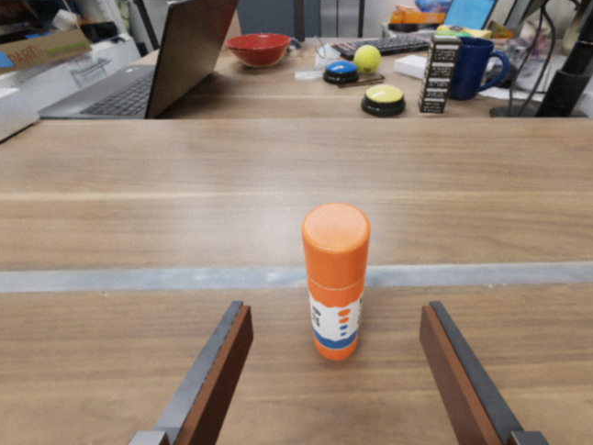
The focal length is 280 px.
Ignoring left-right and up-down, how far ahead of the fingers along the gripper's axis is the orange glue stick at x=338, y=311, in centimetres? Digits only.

2.2

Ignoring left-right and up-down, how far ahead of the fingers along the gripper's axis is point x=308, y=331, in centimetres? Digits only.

6.3

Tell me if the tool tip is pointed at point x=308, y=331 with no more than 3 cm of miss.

No

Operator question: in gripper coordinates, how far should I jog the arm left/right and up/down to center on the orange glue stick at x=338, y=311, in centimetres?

right: 0.1, down: 1.3

